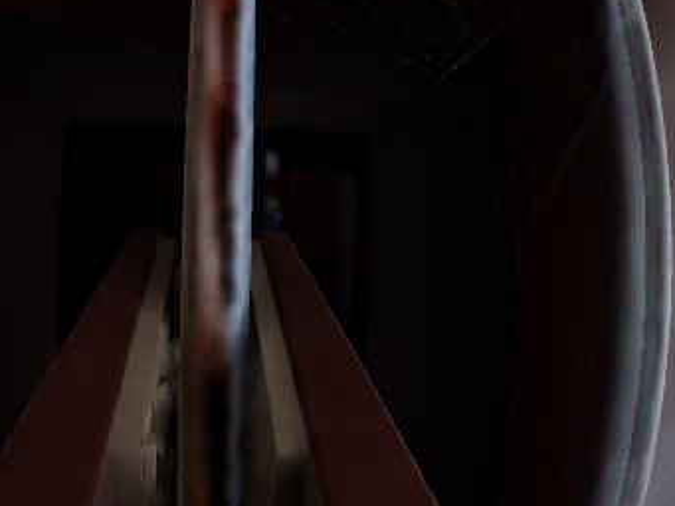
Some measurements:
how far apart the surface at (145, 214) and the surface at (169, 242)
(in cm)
8.7 cm.
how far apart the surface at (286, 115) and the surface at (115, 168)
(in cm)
5.0 cm.
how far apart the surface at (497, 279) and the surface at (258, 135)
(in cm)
8.9 cm.
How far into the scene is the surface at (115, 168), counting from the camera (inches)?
5.5 in.
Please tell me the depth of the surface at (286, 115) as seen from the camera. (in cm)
13.8 cm.
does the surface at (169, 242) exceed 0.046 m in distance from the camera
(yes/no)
Yes.
